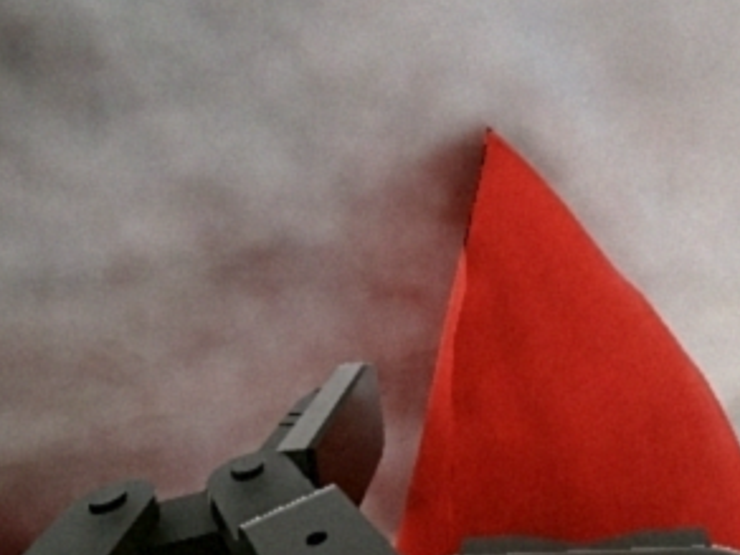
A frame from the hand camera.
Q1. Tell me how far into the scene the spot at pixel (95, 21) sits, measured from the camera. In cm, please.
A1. It's roughly 10.4 centimeters from the lens.

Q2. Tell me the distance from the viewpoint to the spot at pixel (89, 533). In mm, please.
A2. Maybe 106 millimeters.

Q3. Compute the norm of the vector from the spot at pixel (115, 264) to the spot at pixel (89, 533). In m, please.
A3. Around 0.063 meters.

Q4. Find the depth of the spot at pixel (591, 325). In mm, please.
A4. Estimated at 120 millimeters.

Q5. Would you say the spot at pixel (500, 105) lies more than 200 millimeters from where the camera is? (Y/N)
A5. N

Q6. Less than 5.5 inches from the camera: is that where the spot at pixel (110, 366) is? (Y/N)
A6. N

